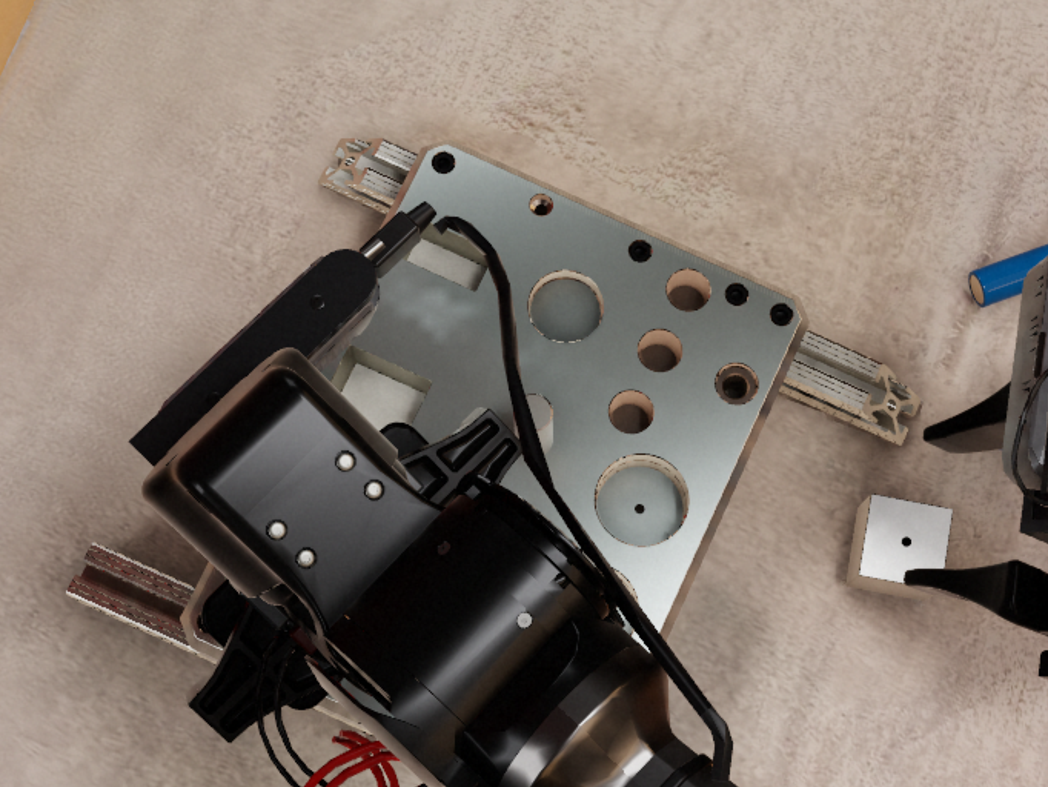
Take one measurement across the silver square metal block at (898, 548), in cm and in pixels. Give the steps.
Real size ≈ 4.5 cm
Edge pixels: (890, 594), (908, 501)
Apparent size = √((908 - 890)² + (594 - 501)²) = 95 px
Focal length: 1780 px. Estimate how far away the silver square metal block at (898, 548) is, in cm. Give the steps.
Distance = focal length × real size / apparent size = 1780 × 4.5 / 95 = 84.3 cm
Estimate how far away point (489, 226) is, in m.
0.773
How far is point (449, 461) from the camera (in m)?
0.627
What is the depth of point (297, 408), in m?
0.476
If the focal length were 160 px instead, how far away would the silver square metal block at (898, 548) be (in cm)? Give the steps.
Distance = focal length × real size / apparent size = 160 × 4.5 / 95 = 7.6 cm
